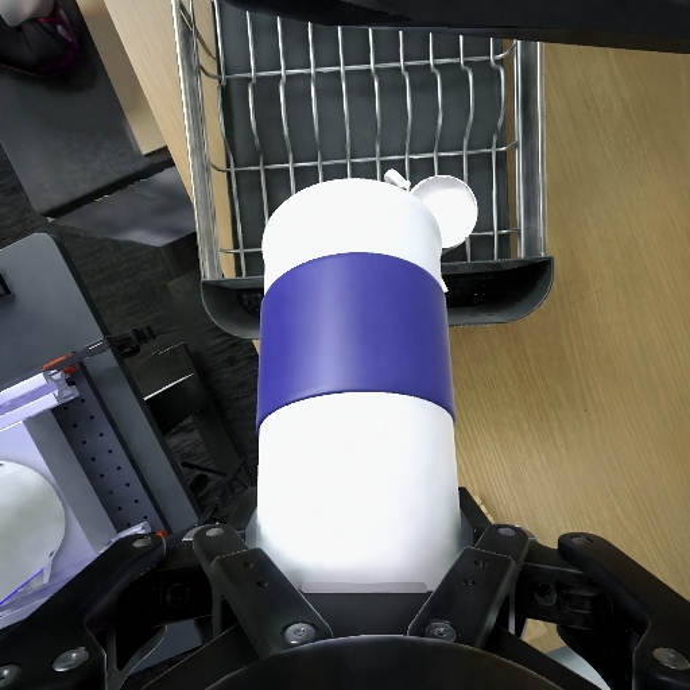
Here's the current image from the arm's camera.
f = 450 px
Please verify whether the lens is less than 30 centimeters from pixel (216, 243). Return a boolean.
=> False
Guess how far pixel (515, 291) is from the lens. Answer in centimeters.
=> 44.0
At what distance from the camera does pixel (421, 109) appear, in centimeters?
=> 47.6
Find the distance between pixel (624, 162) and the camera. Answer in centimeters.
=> 51.4
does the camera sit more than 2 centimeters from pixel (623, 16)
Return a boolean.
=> True
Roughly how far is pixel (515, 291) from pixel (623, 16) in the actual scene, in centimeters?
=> 42.3
